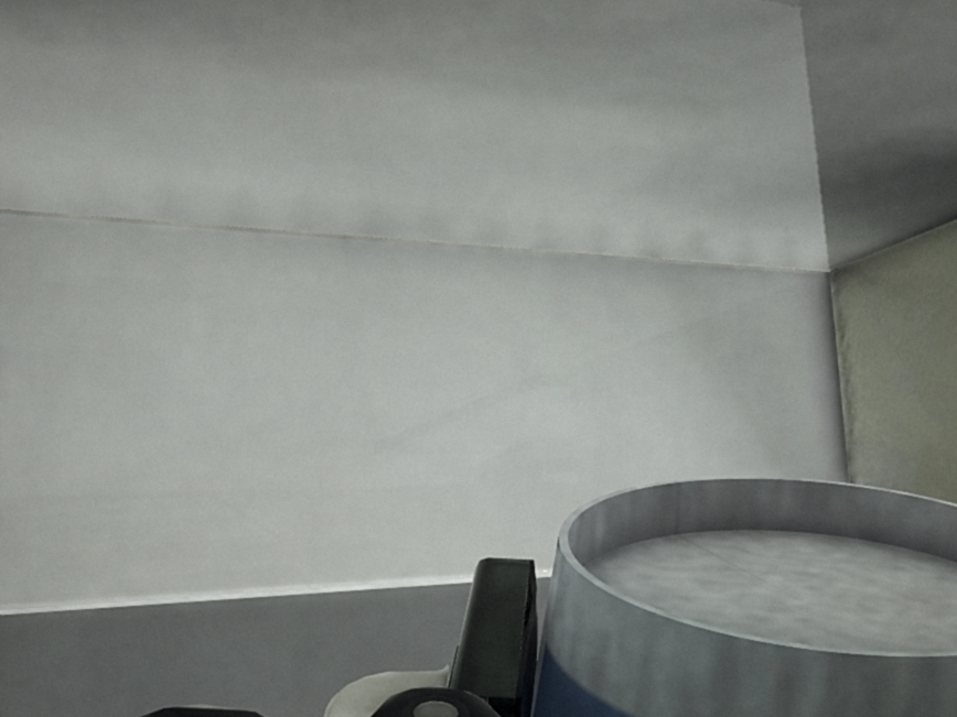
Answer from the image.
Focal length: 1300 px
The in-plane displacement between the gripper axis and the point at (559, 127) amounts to 1.2 inches to the left and 2.0 inches up.
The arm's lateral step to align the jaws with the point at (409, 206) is 2.9 inches to the left.
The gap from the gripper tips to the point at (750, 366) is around 11.4 inches.
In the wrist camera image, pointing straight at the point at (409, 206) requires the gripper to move up.
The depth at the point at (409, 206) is 14.2 inches.
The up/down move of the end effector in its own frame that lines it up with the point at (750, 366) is 1.6 inches down.
